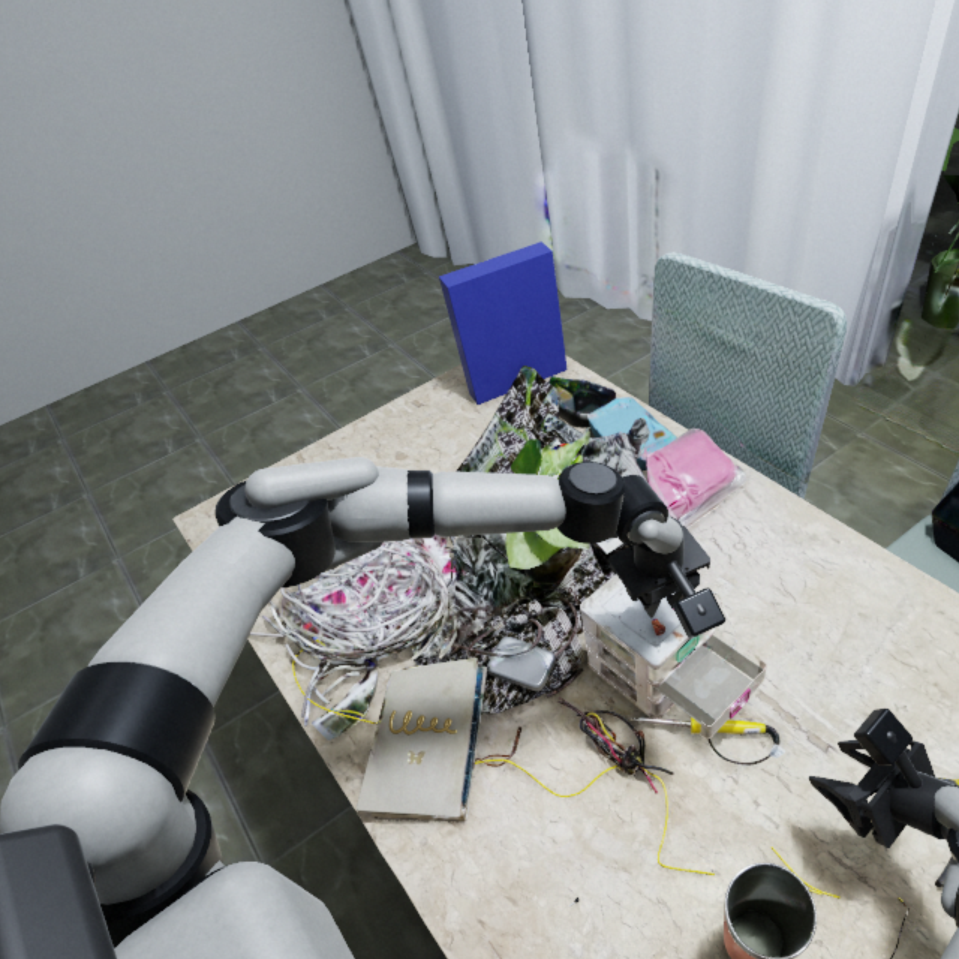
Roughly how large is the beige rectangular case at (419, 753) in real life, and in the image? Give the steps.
Physical size: about 21.3 cm
Edge pixels: (411, 819), (432, 663)
Apparent size = sqrt((432 - 411)^2 + (819 - 663)^2) = 157 px
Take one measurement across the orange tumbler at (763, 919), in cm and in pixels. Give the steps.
Physical size: about 8.9 cm
Edge pixels: (724, 919), (816, 919)
Apparent size = 816 - 724 = 92 px
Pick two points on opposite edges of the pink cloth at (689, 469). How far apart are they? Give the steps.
Physical size: about 14.4 cm
Edge pixels: (671, 443), (716, 506)
Apparent size = sqrt((716 - 671)^2 + (506 - 443)^2) = 77 px
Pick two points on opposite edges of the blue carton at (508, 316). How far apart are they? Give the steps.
Physical size: about 22.5 cm
Edge pixels: (493, 258), (522, 367)
Apparent size = sqrt((522 - 493)^2 + (367 - 258)^2) = 113 px
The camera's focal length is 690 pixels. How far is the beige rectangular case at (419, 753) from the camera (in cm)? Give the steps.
Distance = focal length * physical size / apparent size = 690 * 21.3 / 157 = 93.6 cm
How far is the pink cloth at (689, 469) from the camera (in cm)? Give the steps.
Distance = focal length * physical size / apparent size = 690 * 14.4 / 77 = 129.0 cm
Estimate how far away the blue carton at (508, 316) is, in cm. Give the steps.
Distance = focal length * physical size / apparent size = 690 * 22.5 / 113 = 137.4 cm
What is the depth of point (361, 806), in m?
0.91
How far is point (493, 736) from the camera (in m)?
0.99
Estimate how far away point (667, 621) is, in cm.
90.1
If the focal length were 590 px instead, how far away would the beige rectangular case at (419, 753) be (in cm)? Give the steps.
Distance = focal length * physical size / apparent size = 590 * 21.3 / 157 = 80.0 cm
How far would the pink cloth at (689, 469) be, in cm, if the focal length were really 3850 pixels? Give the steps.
Distance = focal length * physical size / apparent size = 3850 * 14.4 / 77 = 720.0 cm
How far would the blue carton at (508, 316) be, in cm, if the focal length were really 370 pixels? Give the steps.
Distance = focal length * physical size / apparent size = 370 * 22.5 / 113 = 73.7 cm
